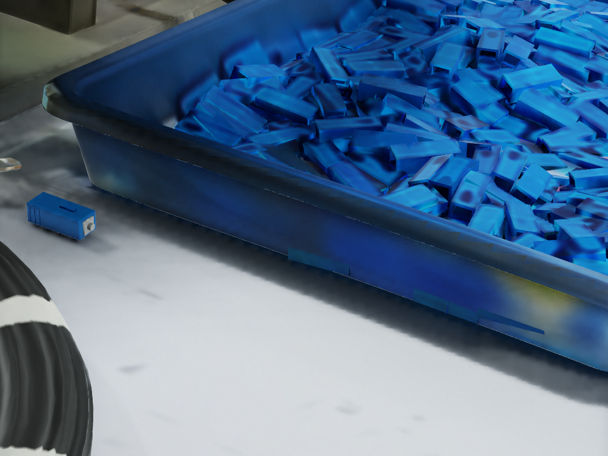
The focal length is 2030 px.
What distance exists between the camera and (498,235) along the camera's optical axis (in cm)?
66.5

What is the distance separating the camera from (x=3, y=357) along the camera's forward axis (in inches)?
21.35

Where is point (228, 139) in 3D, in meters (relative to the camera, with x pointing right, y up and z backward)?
(-0.027, 0.032, -0.724)

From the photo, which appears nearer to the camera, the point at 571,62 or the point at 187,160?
the point at 187,160

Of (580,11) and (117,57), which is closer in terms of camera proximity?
(117,57)

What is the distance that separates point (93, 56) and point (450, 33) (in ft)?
0.463

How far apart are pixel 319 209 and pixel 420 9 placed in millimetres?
217

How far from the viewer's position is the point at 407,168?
71.1 centimetres

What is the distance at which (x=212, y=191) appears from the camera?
0.662 m

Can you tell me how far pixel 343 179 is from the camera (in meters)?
0.703

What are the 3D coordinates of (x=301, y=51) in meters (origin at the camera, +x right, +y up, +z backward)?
(-0.001, 0.070, -0.798)

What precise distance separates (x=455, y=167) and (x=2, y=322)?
0.198 m

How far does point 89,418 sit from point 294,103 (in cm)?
24.1

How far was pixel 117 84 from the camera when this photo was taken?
0.706 meters

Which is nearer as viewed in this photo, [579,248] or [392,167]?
[579,248]

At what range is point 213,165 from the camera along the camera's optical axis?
0.646 metres

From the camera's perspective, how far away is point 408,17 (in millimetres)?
830
